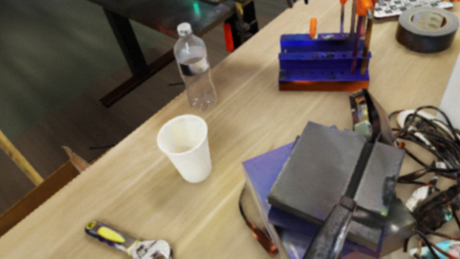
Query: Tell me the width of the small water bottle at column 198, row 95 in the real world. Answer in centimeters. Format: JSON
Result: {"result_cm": 6}
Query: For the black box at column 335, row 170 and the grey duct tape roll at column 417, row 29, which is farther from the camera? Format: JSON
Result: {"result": "grey duct tape roll"}
